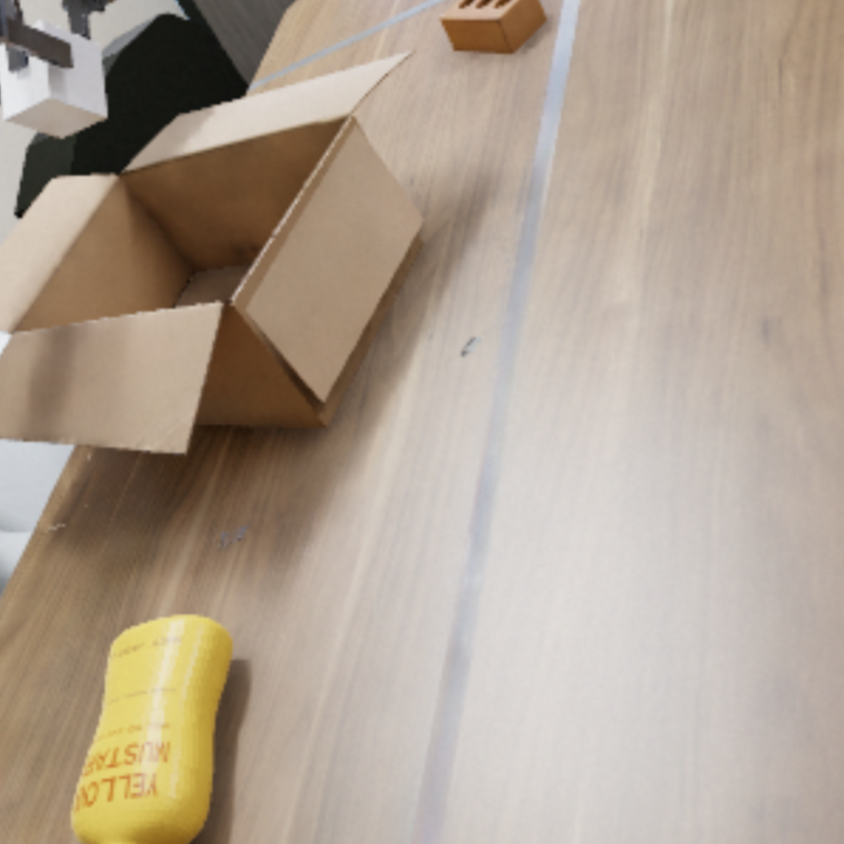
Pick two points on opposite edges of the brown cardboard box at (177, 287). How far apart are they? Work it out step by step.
Actual size ≈ 39.4 cm
Endpoints: (3, 332), (421, 225)
Size in the image = sqrt((421 - 3)^2 + (332 - 225)^2) = 431 px
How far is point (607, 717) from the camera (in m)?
0.50
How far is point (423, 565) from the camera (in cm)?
62.7
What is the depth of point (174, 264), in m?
1.02
